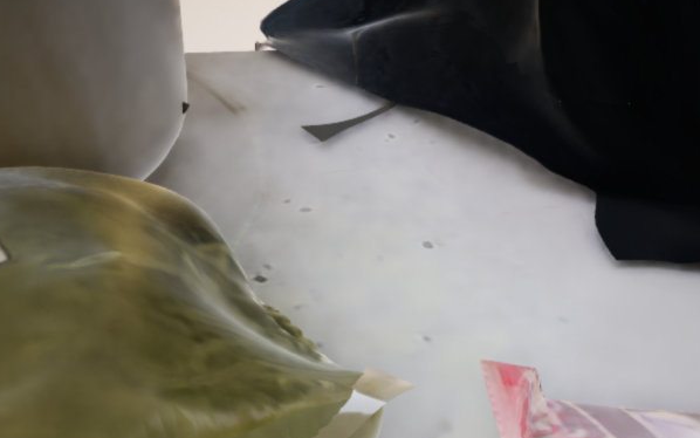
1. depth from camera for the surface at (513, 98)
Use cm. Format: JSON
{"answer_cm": 39.4}
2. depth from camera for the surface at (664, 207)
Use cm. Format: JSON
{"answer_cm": 36.1}
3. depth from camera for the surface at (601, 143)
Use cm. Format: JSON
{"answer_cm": 35.7}
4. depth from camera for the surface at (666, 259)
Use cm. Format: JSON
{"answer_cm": 32.8}
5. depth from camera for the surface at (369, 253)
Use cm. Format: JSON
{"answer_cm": 33.2}
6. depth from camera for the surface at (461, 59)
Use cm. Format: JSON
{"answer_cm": 42.8}
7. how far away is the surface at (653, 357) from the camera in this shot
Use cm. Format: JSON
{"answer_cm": 28.4}
